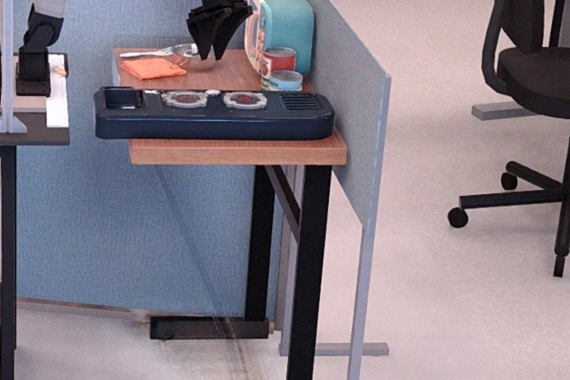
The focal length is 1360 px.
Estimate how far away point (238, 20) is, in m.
2.714
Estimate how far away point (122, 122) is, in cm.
247.2
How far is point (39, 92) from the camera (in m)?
2.672
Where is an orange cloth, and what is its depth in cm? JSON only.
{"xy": [139, 68], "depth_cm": 284.0}
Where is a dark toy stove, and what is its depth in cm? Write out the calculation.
Position in the image: (269, 122)
Opposite edges: (93, 112), (335, 114)
Apparent span = sqrt((335 - 93)^2 + (114 - 112)^2) = 242 px
Real span ≈ 44.9 cm
Distance from the camera = focal length * real span / apparent span = 1360 * 44.9 / 242 = 252.3 cm
